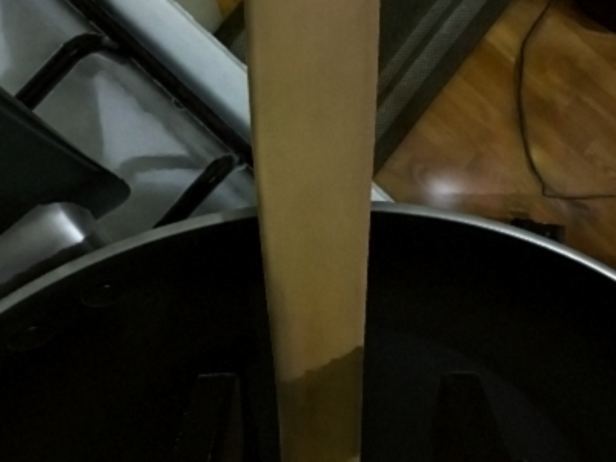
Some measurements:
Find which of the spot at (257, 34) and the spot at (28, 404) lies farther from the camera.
Probably the spot at (28, 404).
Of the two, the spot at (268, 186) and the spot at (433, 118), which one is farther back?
It's the spot at (433, 118).
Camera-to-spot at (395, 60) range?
Roughly 106.5 cm from the viewpoint.
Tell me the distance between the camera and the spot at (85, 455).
I'd say 14.3 cm.
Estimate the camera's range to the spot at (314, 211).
I'd say 9.0 cm.
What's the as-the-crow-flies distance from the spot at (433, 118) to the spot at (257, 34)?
My estimate is 108.9 cm.
